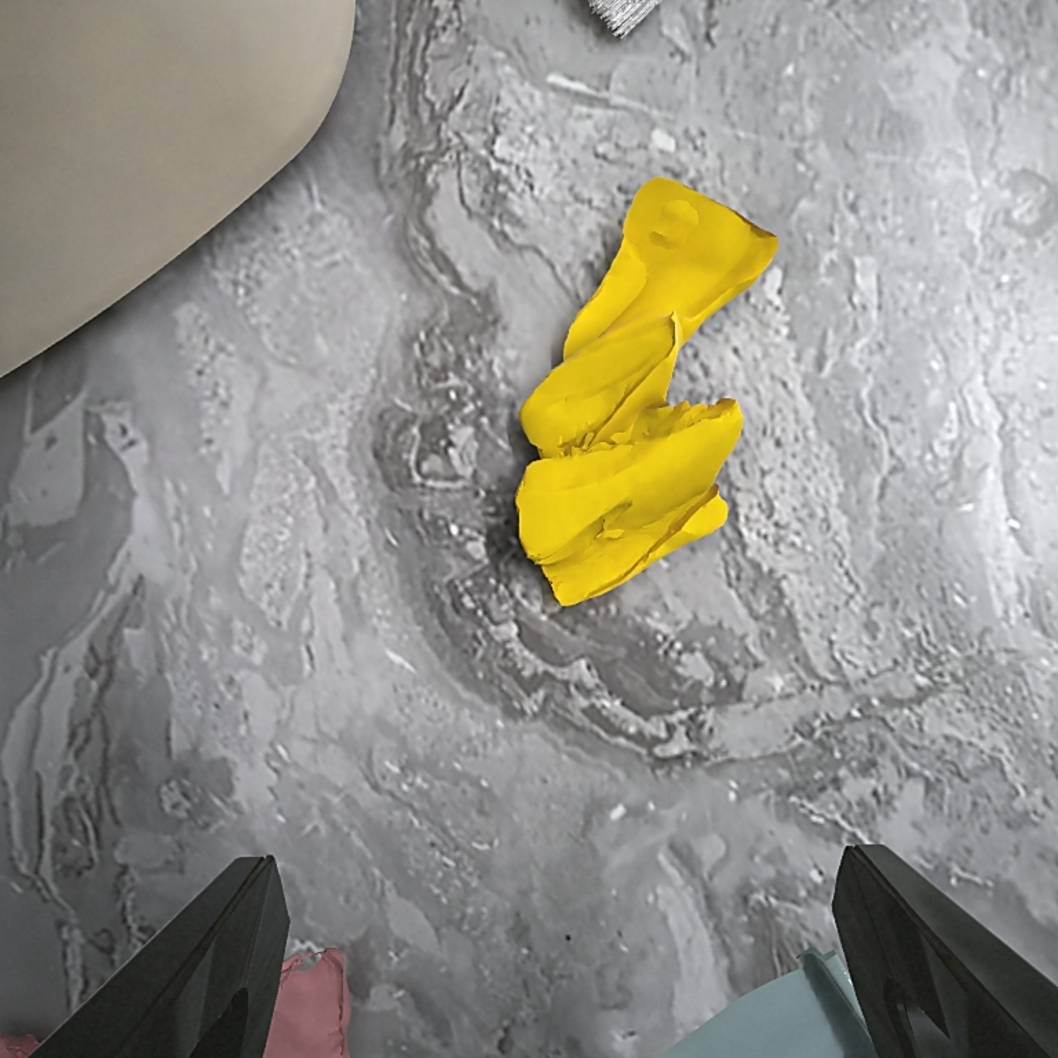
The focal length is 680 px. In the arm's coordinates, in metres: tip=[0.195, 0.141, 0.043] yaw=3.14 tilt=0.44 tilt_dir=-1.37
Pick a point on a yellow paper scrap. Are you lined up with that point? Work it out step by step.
Yellow paper scrap: at (597, 471)
Where the gripper would land: (580, 753)
Error right in the image ≈ 0.008 m
Error up in the image ≈ 0.063 m
Image right, in the arm's axes = (cos(yaw), sin(yaw)) = (cos(3.14), sin(3.14)) = (-1.000, 0.002)
Image up, in the arm's axes = (-sin(yaw), cos(yaw)) = (-0.002, -1.000)
Move = error right × image right + error up × image up = 0.008 × (-1.000, 0.002) + 0.063 × (-0.002, -1.000) = (-0.008, -0.063) m
New position = tip + move = (0.195, 0.141) + (-0.008, -0.063) = (0.187, 0.078) m
Length of the move = √((-0.008)² + (-0.063)²) = 0.064 m
Lined up (within 0.02 m)? 0.064 ≥ 0.02, so no
